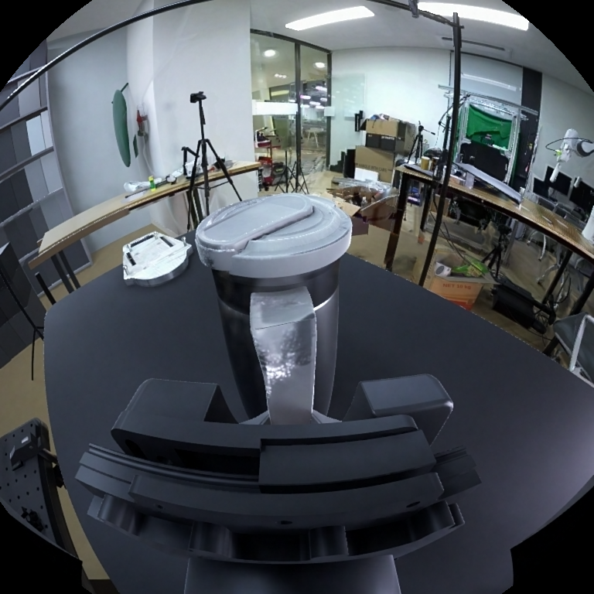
the light grey lid @ [237, 239] range from camera (cm): 10.2
estimated depth of the surface at [437, 317] (cm): 39.7
depth reading for the surface at [482, 346] (cm): 33.7
measured distance the surface at [437, 317] to the light grey lid @ [237, 239] (cm): 41.0
the surface at [209, 323] depth (cm): 39.4
lens-to-surface at [459, 359] distance (cm): 32.4
the surface at [338, 249] depth (from camera) (cm): 11.3
the surface at [231, 324]–the surface at [482, 346] distance (cm): 41.2
